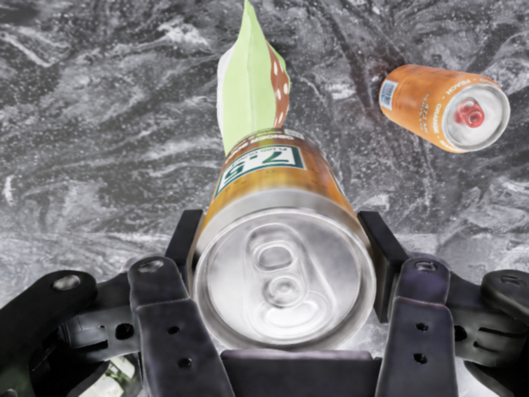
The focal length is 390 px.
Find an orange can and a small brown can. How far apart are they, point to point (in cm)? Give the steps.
Orange can: at (415, 95), depth ≈ 35.8 cm
Small brown can: at (264, 253), depth ≈ 11.5 cm
Offset across the image ≈ 17.6 cm
Depth offset = 35.8 - 11.5 = 24.3 cm
Straight-line distance = √(offset across the image² + depth offset²) = √(17.6² + 24.3²) = 30.0 cm
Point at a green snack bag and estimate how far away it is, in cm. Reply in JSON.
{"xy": [264, 85], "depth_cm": 30.1}
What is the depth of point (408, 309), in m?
0.078
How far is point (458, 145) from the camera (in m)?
0.331
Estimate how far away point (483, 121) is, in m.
0.320
